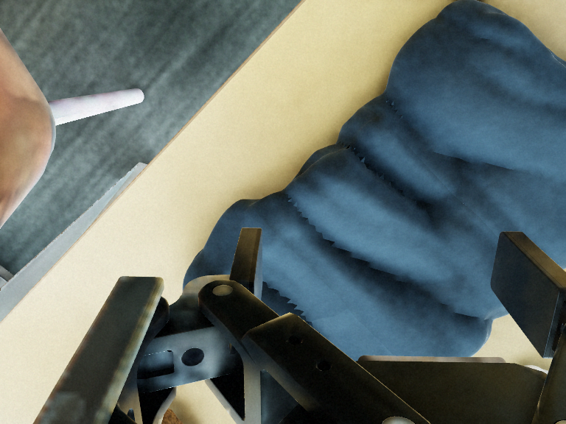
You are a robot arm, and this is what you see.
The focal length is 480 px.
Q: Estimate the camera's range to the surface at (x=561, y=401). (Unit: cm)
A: 7.8 cm.
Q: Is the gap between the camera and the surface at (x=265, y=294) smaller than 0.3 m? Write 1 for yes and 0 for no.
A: 1
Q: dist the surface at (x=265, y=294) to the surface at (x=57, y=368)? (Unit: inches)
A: 6.3 in.
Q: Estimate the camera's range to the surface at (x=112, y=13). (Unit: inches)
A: 36.4 in.
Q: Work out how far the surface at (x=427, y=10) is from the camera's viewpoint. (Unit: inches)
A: 8.5 in.
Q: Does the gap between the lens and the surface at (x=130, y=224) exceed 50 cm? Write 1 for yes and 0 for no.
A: 0
